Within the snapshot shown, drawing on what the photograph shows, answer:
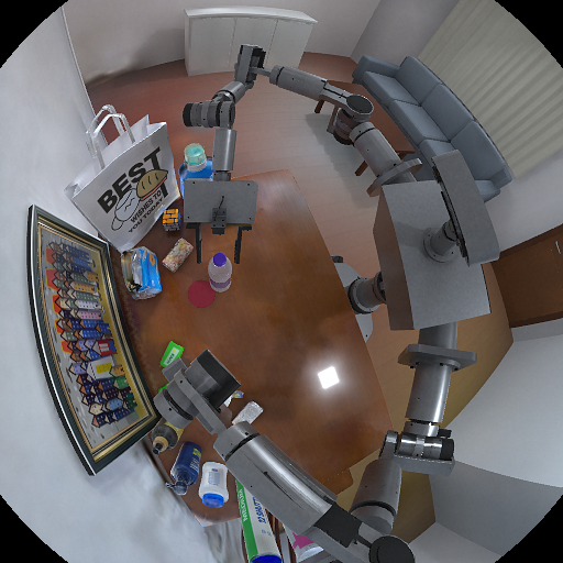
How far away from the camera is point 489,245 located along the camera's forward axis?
0.20m

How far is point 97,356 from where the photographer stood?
470mm

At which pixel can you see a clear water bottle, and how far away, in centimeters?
[220, 284], 63.5 centimeters

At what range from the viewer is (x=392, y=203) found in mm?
425

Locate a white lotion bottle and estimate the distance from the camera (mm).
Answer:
[217,481], 492 mm

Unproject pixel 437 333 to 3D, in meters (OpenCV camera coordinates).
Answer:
(0.316, 0.106, 0.417)

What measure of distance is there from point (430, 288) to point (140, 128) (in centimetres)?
76.8

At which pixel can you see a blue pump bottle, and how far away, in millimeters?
[184,462], 461 millimeters

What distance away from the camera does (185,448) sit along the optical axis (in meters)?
0.55

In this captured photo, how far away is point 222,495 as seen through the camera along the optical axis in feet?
1.43

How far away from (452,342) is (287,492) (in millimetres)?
430

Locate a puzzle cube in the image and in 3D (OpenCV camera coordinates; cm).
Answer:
[174,223], at (-34.2, -18.4, 71.0)

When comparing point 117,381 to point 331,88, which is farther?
point 117,381

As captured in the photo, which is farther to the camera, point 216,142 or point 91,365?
point 91,365

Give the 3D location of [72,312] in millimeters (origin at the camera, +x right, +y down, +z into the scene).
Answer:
(-509, 76, 434)

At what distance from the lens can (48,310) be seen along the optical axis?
1.168 feet

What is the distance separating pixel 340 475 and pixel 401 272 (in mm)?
1171

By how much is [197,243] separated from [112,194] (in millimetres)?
291

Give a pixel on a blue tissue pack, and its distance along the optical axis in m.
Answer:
(139, 269), 0.618 m

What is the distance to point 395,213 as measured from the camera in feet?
1.38

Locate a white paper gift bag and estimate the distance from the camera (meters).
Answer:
[117,197], 0.506 meters

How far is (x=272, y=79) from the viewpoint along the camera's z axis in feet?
1.54

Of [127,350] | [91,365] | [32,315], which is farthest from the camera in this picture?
[127,350]
